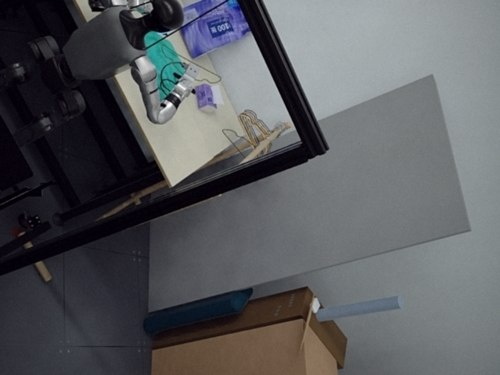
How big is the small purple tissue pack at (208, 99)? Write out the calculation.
Physical size ≈ 13.8 cm
Edge pixels: (205, 84), (212, 111)
Apparent size = √((212 - 205)² + (111 - 84)²) = 28 px
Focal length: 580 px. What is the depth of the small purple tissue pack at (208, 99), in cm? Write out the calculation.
Distance = focal length · physical size / apparent size = 580 · 13.8 / 28 = 285.9 cm
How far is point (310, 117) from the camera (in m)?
1.266
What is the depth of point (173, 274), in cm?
320.8
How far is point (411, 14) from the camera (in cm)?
259.8
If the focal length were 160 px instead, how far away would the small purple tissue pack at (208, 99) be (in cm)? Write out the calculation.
Distance = focal length · physical size / apparent size = 160 · 13.8 / 28 = 78.9 cm
